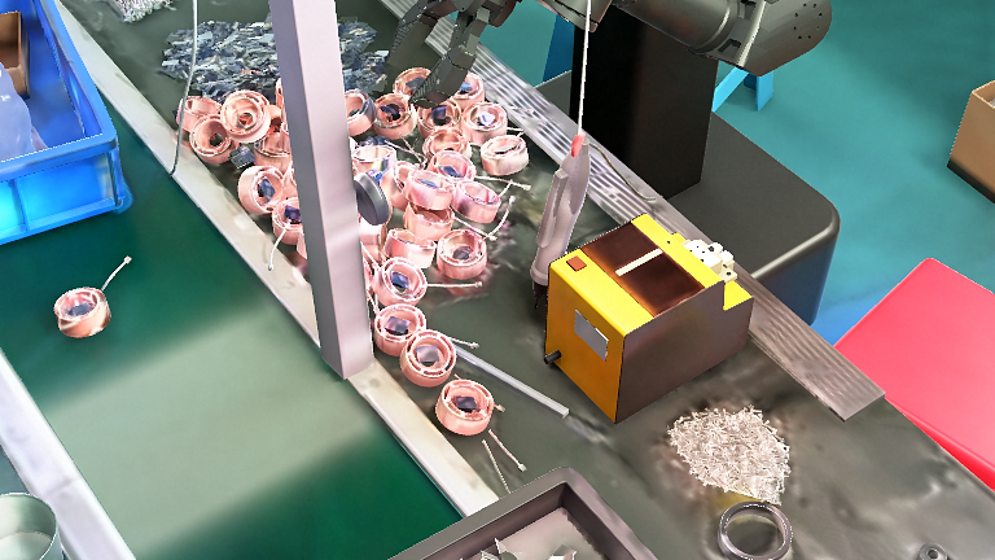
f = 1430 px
Could you tell me how far apart the pink housing @ x=448, y=412 and the grey electric screwdriver @ x=555, y=233 really are? 21 cm
Which object has the greater depth, the black crate @ x=464, y=533 or the yellow screw feeder @ x=610, y=333? the yellow screw feeder
Looking at the yellow screw feeder @ x=610, y=333, how wide is it? 22 cm
